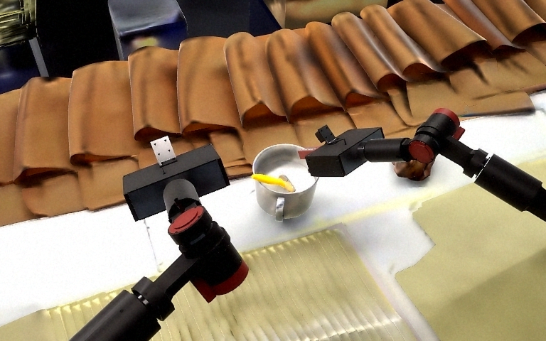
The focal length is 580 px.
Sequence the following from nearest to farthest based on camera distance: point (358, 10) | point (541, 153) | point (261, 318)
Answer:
point (261, 318) → point (541, 153) → point (358, 10)

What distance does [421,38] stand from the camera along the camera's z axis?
1587 mm

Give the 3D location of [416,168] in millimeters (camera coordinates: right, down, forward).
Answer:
(327, -4, 1310)

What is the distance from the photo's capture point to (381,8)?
166.6 centimetres

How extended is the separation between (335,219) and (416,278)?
21.1cm

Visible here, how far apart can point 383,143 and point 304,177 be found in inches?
9.45

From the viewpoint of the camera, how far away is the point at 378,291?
113.1 centimetres

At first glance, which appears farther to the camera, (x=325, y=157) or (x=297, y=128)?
(x=297, y=128)

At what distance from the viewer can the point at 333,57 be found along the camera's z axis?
1.519 meters

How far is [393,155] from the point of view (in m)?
1.019

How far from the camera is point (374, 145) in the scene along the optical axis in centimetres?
105.2

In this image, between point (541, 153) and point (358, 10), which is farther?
point (358, 10)

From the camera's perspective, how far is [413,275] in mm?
1157

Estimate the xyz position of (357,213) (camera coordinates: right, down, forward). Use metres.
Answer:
(0.185, 0.094, 1.265)

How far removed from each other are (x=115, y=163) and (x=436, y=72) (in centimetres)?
87.4

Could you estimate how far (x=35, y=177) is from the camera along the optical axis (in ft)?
4.273

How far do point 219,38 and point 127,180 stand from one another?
89.1cm

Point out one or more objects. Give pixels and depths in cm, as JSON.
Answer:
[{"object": "white underlay sheet", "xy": [354, 244], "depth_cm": 120.6}, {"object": "yellow handled brush", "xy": [286, 184], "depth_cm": 119.8}]
